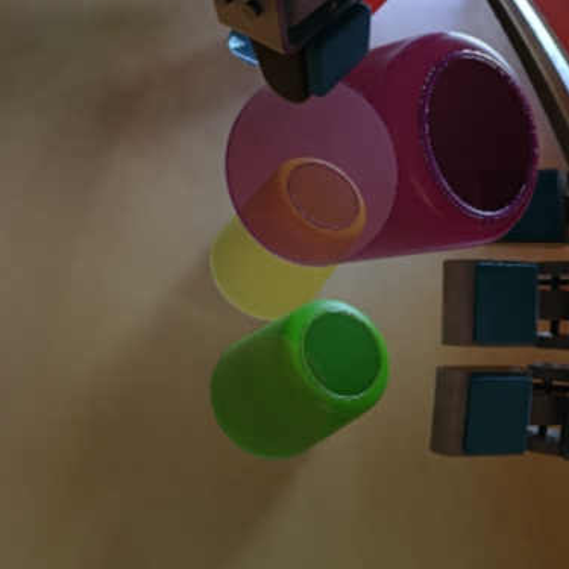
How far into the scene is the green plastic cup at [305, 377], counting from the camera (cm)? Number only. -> 19.3
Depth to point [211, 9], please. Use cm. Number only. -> 41.4
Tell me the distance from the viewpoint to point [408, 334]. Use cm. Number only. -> 33.7
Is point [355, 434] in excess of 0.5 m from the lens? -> no
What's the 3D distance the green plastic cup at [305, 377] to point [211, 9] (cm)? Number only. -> 39.4
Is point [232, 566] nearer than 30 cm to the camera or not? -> yes
